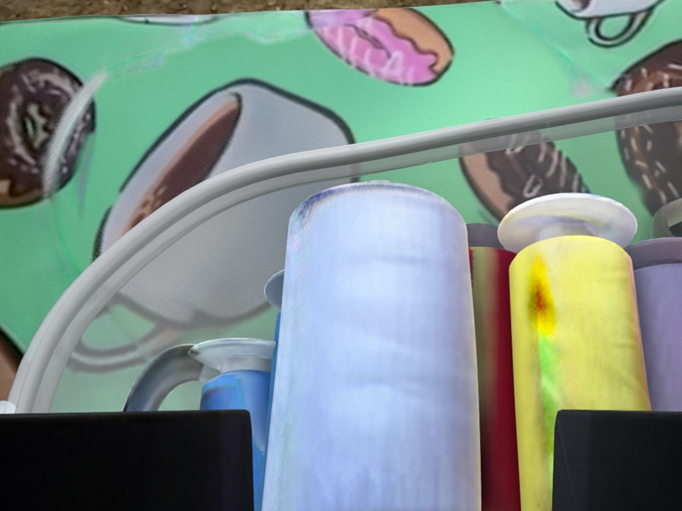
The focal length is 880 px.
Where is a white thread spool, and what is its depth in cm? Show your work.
Pixel: (390, 322)
Opposite edges: (278, 349), (476, 349)
Span in the image = 476 - 278 = 198 px
True span ≈ 2.8 cm
Depth = focal length * true span / span in the image = 880 * 2.8 / 198 = 12.4 cm
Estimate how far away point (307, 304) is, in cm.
12.5
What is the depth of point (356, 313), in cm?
12.0
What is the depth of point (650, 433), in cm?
6.1
